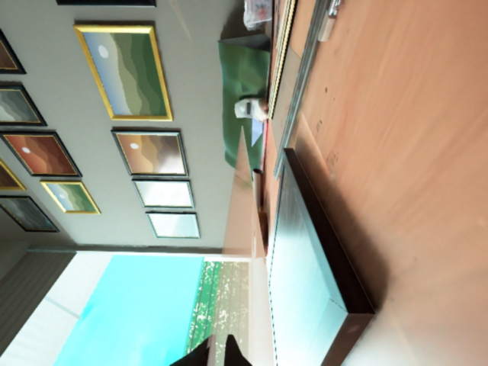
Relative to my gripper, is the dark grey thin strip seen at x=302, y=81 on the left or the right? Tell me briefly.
I'm going with right.
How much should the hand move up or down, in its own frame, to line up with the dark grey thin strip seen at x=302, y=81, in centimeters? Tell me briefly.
23.5 centimetres up in the tool frame.
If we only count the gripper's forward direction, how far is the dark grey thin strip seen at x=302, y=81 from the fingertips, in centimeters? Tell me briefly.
It's 13.7 centimetres.
